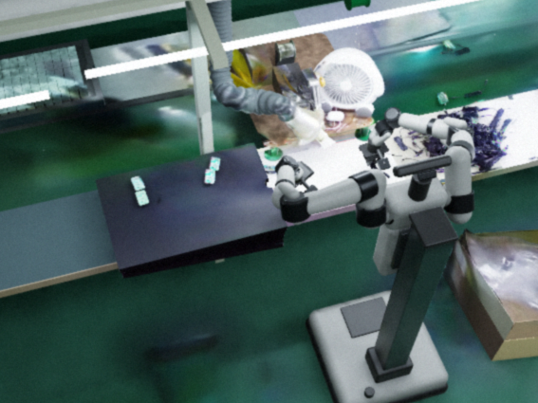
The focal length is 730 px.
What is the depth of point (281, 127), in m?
2.968
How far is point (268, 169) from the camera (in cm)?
292.1
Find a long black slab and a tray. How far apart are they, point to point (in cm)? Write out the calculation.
Long black slab: at (273, 245), depth ≈ 270.5 cm
Tray: at (26, 117), depth ≈ 305.2 cm
Gap in the image plane ≈ 115.4 cm
Depth gap = 305.2 - 270.5 = 34.7 cm
Total distance = sqrt(gap in the image plane^2 + depth gap^2) = sqrt(115.4^2 + 34.7^2) = 120.5 cm
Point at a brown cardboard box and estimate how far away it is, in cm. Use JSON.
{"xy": [468, 294], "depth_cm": 329.5}
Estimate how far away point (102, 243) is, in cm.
273.7
